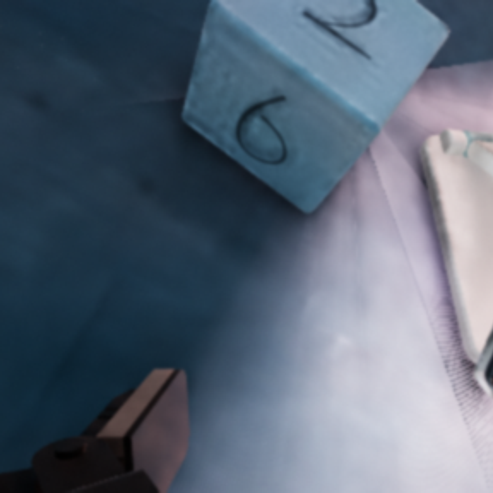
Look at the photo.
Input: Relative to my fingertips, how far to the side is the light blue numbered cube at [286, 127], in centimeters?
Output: left by 2.2
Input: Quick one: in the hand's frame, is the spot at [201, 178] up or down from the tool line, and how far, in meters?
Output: up by 0.049
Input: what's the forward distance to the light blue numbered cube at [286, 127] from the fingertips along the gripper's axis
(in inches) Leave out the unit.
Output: 3.4
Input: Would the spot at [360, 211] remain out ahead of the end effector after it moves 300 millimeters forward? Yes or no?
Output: no
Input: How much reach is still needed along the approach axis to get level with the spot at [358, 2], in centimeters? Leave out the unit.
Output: 9.7
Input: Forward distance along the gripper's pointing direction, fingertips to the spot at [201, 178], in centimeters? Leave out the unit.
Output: 10.6
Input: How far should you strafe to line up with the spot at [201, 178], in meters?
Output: left by 0.060
